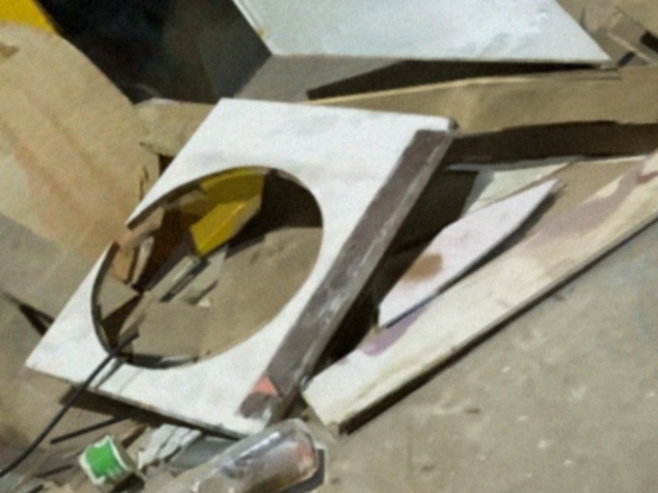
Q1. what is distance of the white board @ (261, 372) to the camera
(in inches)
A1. 45.1 in or so.

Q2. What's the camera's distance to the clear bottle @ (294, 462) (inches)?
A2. It's 38.8 in away.

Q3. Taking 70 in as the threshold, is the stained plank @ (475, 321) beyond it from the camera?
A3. no

